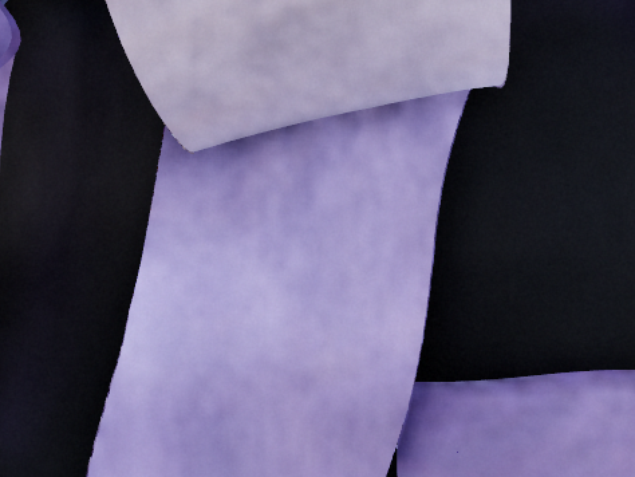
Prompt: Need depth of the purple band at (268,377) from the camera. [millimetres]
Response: Depth: 139mm.

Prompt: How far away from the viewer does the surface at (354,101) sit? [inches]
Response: Looks like 5.3in.

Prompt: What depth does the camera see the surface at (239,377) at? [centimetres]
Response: The camera is 13.9cm from the surface at (239,377).

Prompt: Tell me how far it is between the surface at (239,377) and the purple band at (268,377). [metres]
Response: approx 0.004m

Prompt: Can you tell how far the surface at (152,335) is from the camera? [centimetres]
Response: Maybe 14.1cm.

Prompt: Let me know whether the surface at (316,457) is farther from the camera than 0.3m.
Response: no

